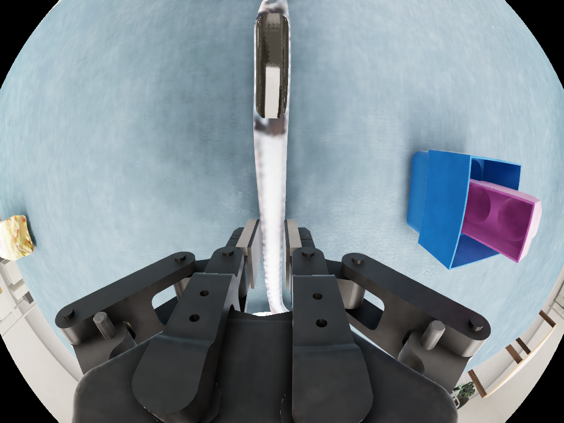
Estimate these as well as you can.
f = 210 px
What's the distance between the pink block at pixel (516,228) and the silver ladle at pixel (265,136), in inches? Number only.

7

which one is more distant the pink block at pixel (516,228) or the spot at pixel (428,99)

spot at pixel (428,99)

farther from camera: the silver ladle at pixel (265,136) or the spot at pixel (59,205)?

spot at pixel (59,205)

